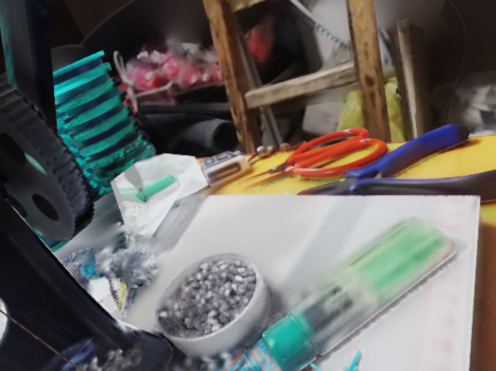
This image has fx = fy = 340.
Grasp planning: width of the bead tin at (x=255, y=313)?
49 millimeters.
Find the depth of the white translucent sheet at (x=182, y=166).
315 millimeters.
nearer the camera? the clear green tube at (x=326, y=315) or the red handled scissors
The clear green tube.
